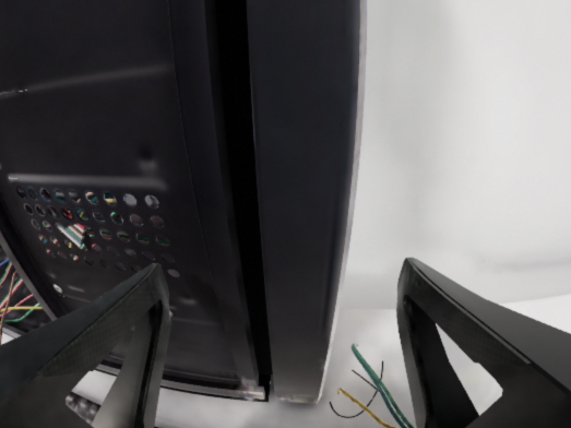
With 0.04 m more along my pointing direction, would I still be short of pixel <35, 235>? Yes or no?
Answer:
no
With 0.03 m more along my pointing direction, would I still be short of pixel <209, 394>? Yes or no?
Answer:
no
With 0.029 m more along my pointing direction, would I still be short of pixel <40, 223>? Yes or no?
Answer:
no
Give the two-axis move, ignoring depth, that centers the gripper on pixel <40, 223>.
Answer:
0.100 m left, 0.008 m up
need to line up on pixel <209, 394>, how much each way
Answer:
0.043 m left, 0.120 m down
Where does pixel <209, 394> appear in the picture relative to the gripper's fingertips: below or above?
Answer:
below
